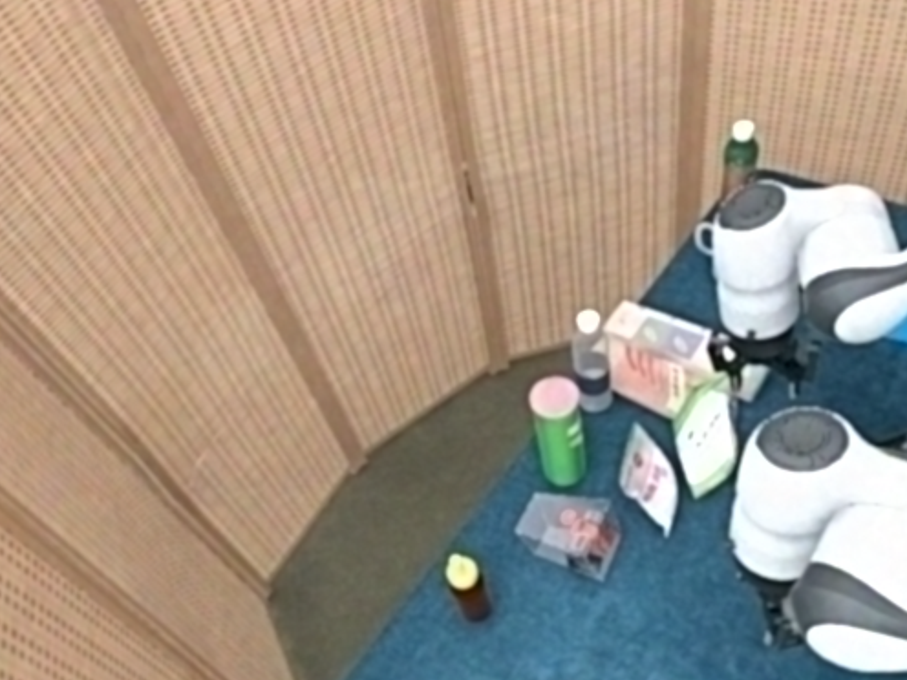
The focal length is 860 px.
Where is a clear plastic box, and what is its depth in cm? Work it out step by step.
Position in the image: (576, 525)
Edges: (526, 509), (616, 545)
Size in pixels = sqrt((616 - 526)**2 + (545 - 509)**2) = 97 px
True size ~ 15.0 cm
Distance from the camera = focal length * true size / size in pixels = 860 * 15.0 / 97 = 133.0 cm
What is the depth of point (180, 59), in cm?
146.8
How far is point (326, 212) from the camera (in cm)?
184.6
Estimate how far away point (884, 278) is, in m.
0.844
